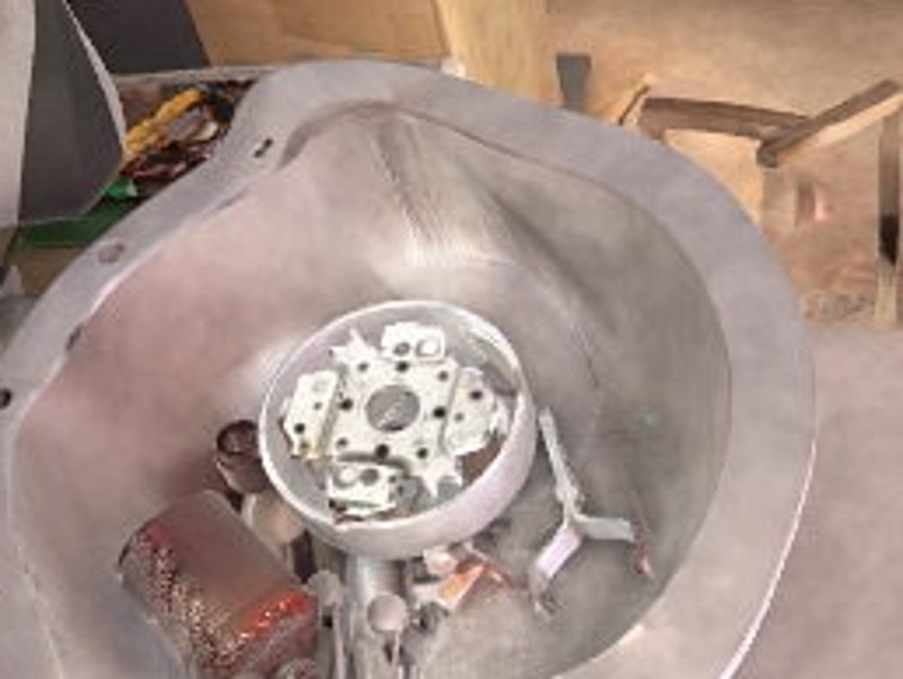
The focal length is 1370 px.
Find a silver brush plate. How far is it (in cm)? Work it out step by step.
Pixel: (460, 439)
Opposite edges: (303, 461), (482, 372)
Span in the image = sqrt((482 - 303)^2 + (461 - 372)^2) = 200 px
Real span: about 8.8 cm
Depth = focal length * real span / span in the image = 1370 * 8.8 / 200 = 60.3 cm
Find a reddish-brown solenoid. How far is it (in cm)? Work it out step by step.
Pixel: (239, 589)
Opposite edges: (177, 664), (286, 563)
Span in the image = sqrt((286 - 177)^2 + (664 - 563)^2) = 149 px
Real span: about 6.2 cm
Depth = focal length * real span / span in the image = 1370 * 6.2 / 149 = 57.0 cm
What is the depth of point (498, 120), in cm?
61.1
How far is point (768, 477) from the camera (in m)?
0.47
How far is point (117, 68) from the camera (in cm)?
124.0
